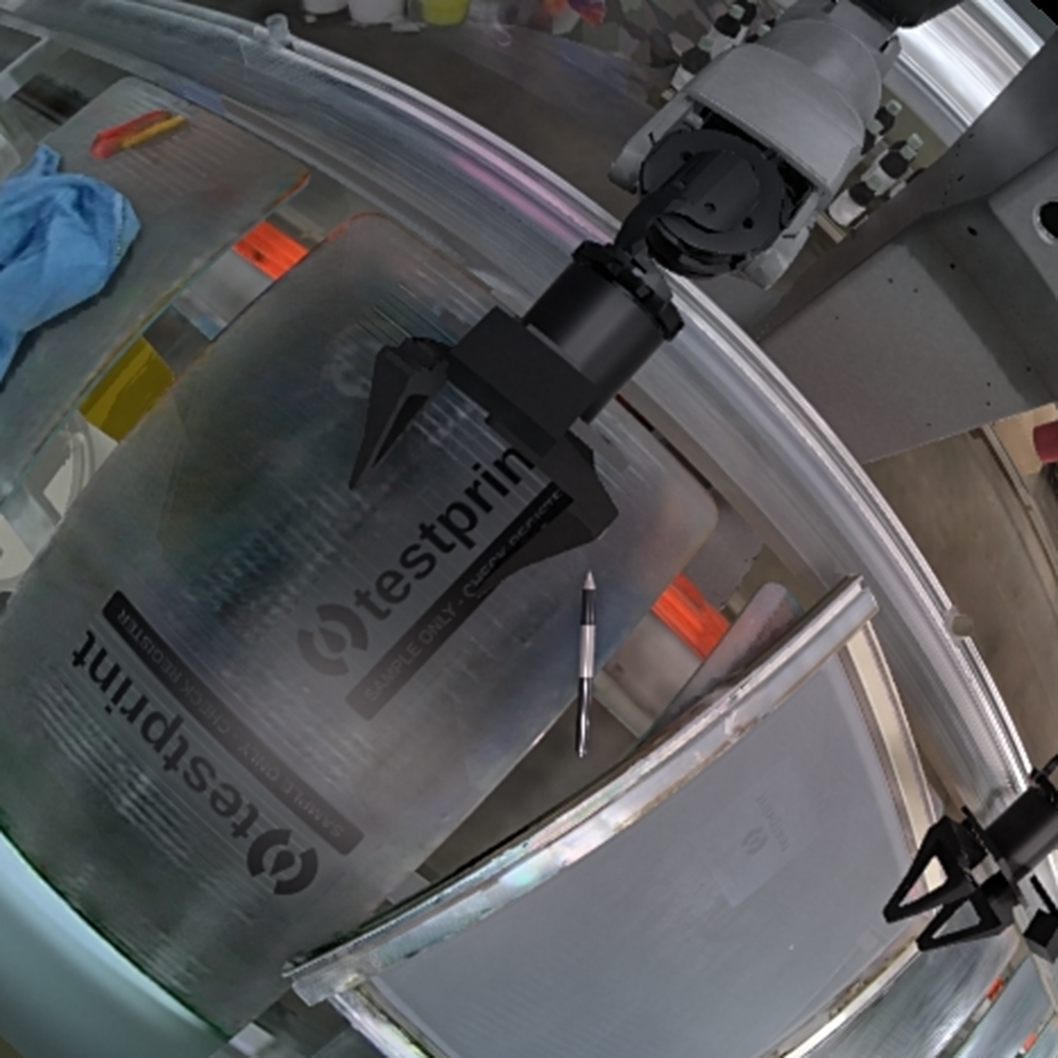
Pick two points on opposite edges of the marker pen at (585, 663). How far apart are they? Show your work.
Real size ≈ 13.8 cm
Opposite edges: (581, 756), (590, 571)
Size in pixels = √((590 - 581)² + (756 - 571)²) = 185 px
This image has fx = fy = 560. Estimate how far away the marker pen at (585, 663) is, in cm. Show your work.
Distance = focal length × real size / size in pixels = 560 × 13.8 / 185 = 41.8 cm
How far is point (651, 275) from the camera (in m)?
0.191
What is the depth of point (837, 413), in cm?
48.0
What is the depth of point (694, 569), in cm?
98.2
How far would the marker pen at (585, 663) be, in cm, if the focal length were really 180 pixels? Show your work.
Distance = focal length × real size / size in pixels = 180 × 13.8 / 185 = 13.4 cm
